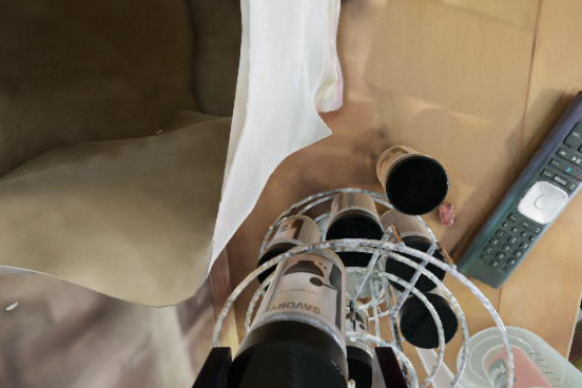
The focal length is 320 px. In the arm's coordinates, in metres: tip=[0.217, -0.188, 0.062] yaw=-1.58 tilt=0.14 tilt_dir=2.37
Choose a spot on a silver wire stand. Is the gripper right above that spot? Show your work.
Silver wire stand: pixel (357, 287)
Going straight down, the gripper lands at: (304, 354)
Error right in the image ~ 0.025 m
Error up in the image ~ -0.010 m (as if seen from straight overhead; perspective puts the point's pixel above the landing spot)
Image right, in the arm's axes = (cos(yaw), sin(yaw)) = (cos(-1.58), sin(-1.58)) = (-0.009, -1.000)
Image up, in the arm's axes = (-sin(yaw), cos(yaw)) = (1.000, -0.009)
Move = error right * image right + error up * image up = 0.025 * (-0.009, -1.000) + (-0.010) * (1.000, -0.009) = (-0.010, -0.025) m
Target = tip + move = (0.217, -0.188) + (-0.010, -0.025) = (0.207, -0.213) m
Length of the move = sqrt((-0.010)**2 + (-0.025)**2) = 0.027 m
Lined up (within 0.02 m)? 0.027 >= 0.02, so no
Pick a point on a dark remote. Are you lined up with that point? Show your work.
Dark remote: pixel (565, 152)
Going straight down, the gripper lands at: (304, 354)
Error right in the image ~ 0.202 m
Error up in the image ~ 0.065 m
Image right, in the arm's axes = (cos(yaw), sin(yaw)) = (cos(-1.58), sin(-1.58)) = (-0.009, -1.000)
Image up, in the arm's axes = (-sin(yaw), cos(yaw)) = (1.000, -0.009)
Move = error right * image right + error up * image up = 0.202 * (-0.009, -1.000) + 0.065 * (1.000, -0.009) = (0.063, -0.203) m
Target = tip + move = (0.217, -0.188) + (0.063, -0.203) = (0.280, -0.391) m
Length of the move = sqrt(0.063**2 + (-0.203)**2) = 0.213 m
Lined up (within 0.02 m)? 0.213 >= 0.02, so no
